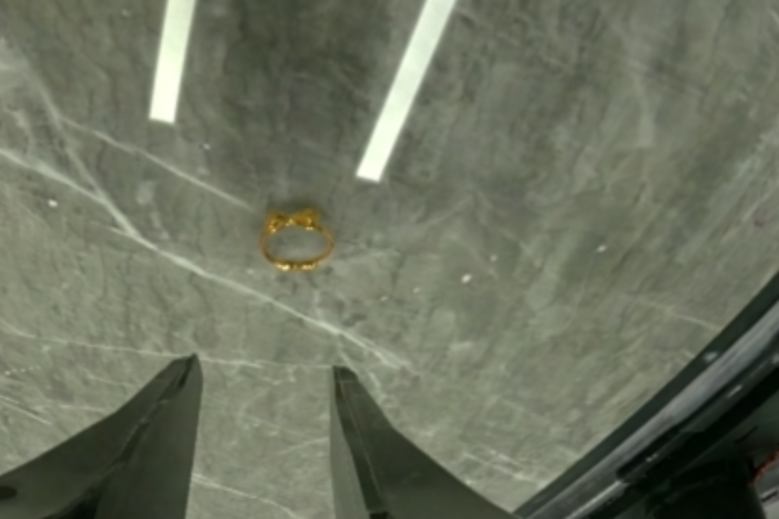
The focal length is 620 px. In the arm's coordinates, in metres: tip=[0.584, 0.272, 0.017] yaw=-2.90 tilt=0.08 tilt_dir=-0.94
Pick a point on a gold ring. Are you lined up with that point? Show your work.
Gold ring: pixel (273, 224)
Going straight down, the gripper lands at: (270, 228)
Offset right in the image: about 0.001 m
Offset up in the image: about 0.002 m
Image right, in the arm's axes = (cos(yaw), sin(yaw)) = (cos(-2.90), sin(-2.90)) = (-0.971, -0.239)
Image up, in the arm's axes = (-sin(yaw), cos(yaw)) = (0.239, -0.971)
Move = offset right * image right + offset up * image up = 0.001 * (-0.971, -0.239) + 0.002 * (0.239, -0.971) = (0.000, -0.002) m
Target = tip + move = (0.584, 0.272) + (0.000, -0.002) = (0.584, 0.270) m
Length of the move = sqrt(0.000^2 + (-0.002)^2) = 0.002 m
Lined up (within 0.02 m)? 0.002 < 0.02, so yes
